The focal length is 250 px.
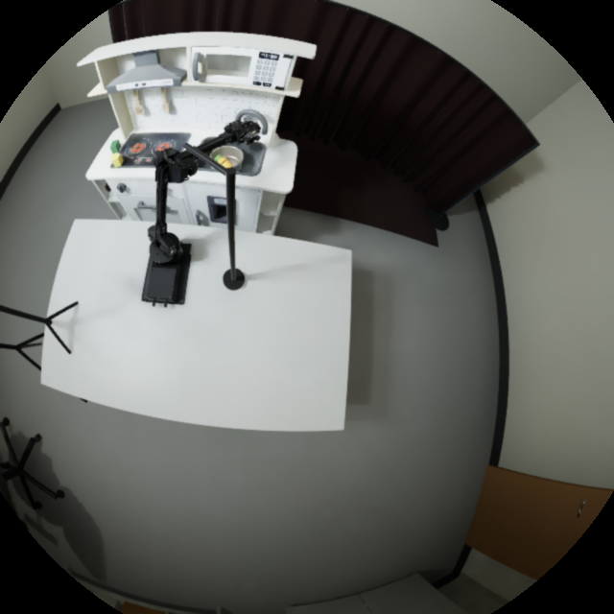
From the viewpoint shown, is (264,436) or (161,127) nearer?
(161,127)

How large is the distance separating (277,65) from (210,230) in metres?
0.561

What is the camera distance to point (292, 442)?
110.0 cm

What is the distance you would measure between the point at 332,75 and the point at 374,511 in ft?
8.667

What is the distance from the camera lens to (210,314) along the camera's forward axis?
711 mm

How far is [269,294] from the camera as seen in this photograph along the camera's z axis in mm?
772

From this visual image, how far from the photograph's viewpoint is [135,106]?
0.514m

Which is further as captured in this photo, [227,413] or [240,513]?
[240,513]

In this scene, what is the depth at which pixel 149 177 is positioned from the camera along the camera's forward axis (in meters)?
0.620

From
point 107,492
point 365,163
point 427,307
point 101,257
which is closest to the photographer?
point 101,257

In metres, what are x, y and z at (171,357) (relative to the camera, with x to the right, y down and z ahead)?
(-0.407, 0.151, 0.653)

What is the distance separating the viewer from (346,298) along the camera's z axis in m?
0.840

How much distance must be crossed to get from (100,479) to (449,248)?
9.083ft

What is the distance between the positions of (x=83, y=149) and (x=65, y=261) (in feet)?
4.569

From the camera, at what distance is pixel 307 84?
1076mm

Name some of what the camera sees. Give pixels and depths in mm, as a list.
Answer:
- microwave door (234, 66): 415 mm

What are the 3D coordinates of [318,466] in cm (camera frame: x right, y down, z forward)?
(5.8, 83.5, 110.3)

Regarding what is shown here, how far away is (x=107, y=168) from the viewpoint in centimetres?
58.0
